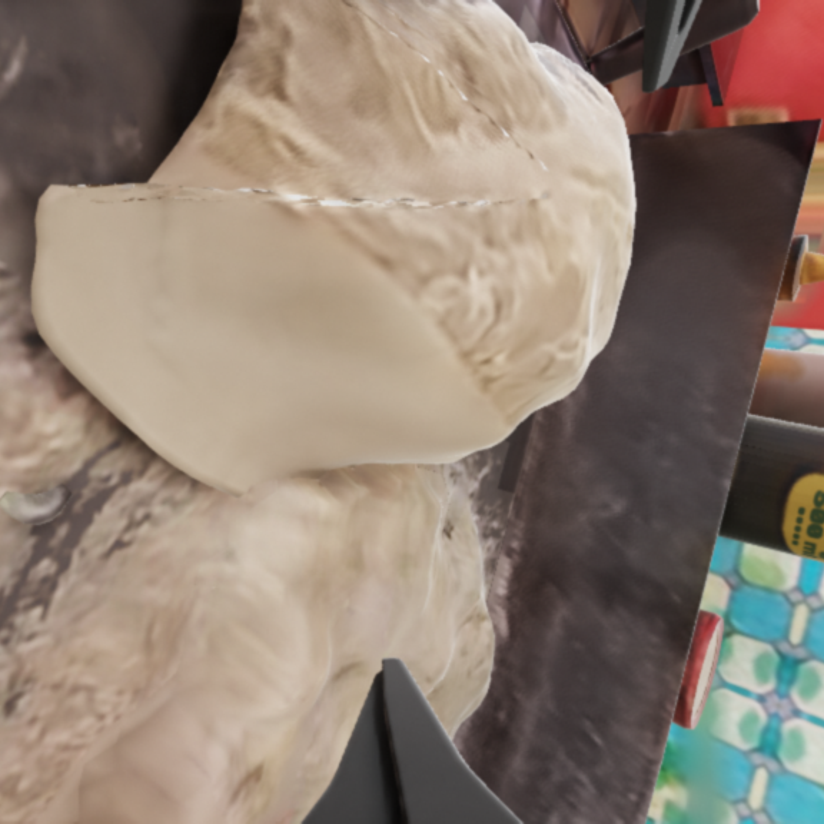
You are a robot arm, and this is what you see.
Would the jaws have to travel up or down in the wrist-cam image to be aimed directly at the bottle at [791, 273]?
Up.

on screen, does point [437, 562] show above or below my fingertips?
Above.

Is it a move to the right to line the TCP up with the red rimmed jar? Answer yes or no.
Yes.

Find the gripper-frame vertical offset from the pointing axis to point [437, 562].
Down 110 mm.

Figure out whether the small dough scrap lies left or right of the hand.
Left.

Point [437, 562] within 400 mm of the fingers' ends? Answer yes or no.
Yes.

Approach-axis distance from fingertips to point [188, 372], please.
111 mm.

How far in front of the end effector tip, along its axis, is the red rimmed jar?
253 mm.

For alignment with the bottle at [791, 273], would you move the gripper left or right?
Right.

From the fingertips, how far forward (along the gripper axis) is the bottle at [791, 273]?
329 mm.

